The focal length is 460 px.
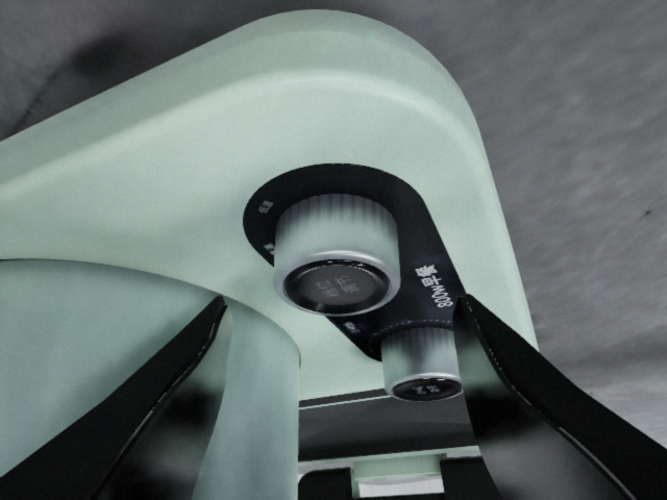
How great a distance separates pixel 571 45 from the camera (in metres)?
0.145

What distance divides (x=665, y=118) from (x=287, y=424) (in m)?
0.178

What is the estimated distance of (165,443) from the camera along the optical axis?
8.1cm

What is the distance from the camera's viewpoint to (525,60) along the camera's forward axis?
0.149 m

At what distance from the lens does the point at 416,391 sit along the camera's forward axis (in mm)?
182

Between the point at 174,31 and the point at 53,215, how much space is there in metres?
0.065

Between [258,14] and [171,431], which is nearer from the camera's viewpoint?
[171,431]

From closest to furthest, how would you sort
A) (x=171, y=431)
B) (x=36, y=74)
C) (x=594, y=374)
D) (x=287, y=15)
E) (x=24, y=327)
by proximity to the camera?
1. (x=171, y=431)
2. (x=287, y=15)
3. (x=24, y=327)
4. (x=36, y=74)
5. (x=594, y=374)

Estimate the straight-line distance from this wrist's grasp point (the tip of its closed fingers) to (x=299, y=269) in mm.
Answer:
14

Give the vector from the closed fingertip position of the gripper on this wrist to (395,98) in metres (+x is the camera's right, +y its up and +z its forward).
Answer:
(0.011, 0.043, -0.023)

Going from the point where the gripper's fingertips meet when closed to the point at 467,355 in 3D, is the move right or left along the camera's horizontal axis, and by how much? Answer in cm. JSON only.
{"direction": "right", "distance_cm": 2.8}

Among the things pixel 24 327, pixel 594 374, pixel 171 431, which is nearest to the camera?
pixel 171 431

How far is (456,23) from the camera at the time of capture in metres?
0.139

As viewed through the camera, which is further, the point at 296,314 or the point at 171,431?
the point at 296,314

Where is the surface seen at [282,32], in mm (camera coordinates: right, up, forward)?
(-11, 46, 98)

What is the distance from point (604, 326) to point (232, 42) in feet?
1.015

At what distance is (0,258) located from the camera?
0.140 metres

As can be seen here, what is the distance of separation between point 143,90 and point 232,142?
0.088 feet

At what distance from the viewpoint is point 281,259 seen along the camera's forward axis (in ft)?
0.368

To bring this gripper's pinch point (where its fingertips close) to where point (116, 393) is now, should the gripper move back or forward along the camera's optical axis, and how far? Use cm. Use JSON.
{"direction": "back", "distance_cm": 3.5}

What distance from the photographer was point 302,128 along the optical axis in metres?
0.099

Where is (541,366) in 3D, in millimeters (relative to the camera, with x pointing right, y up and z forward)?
(39, -22, 88)

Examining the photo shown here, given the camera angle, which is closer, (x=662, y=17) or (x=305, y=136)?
(x=305, y=136)

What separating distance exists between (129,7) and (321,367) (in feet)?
0.519

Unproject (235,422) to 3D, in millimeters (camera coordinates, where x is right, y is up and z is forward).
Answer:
(-31, -54, 143)

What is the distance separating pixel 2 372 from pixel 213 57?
99 millimetres

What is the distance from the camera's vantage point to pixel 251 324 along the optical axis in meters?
0.166
